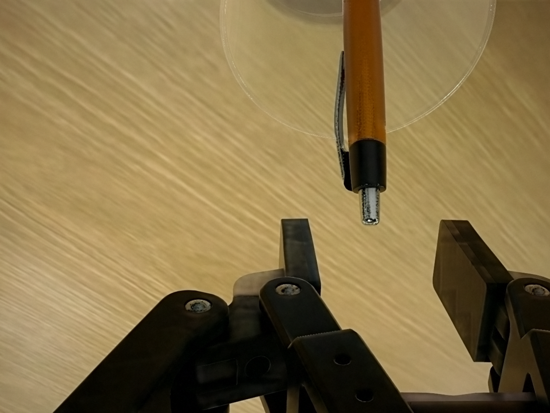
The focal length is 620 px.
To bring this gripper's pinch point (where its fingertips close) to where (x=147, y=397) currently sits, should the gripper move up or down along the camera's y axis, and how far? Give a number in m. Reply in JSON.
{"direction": "down", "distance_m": 0.018}

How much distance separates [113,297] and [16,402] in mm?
147

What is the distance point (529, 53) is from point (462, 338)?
0.185 metres

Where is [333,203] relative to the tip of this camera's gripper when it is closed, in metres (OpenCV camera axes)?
(0.005, -0.014, 0.168)

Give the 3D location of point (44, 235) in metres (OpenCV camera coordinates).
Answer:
(-0.132, 0.016, 0.355)

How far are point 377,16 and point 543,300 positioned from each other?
117 millimetres

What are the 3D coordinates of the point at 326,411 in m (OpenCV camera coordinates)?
(0.008, 0.030, 0.090)

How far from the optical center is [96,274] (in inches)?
14.80

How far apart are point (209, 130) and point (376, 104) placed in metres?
0.134

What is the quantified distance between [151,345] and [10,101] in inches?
9.07

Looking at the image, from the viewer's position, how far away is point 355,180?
19.1 centimetres

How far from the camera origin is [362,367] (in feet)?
0.320

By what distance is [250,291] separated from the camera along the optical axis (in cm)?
13.8

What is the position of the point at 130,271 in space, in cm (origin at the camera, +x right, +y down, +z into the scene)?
(-8.8, 3.9, 37.5)

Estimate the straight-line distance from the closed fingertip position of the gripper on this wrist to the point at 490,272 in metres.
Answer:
0.041

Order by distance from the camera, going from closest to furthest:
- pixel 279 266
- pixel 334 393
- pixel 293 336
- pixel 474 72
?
pixel 334 393 → pixel 293 336 → pixel 279 266 → pixel 474 72

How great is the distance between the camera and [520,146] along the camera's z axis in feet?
1.055

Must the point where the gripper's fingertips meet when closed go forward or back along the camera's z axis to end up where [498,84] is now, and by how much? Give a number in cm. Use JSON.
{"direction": "forward", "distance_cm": 12.2}

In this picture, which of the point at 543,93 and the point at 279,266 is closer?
the point at 279,266

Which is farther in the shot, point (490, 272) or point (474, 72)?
point (474, 72)

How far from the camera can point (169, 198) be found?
33.9 centimetres

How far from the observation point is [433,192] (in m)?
0.340

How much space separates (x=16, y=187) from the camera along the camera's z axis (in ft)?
1.091

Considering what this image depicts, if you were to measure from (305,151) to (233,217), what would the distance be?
60 millimetres

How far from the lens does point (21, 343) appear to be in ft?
1.368

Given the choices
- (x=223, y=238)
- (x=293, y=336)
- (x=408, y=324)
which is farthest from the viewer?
(x=408, y=324)

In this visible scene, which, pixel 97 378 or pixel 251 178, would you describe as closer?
pixel 97 378
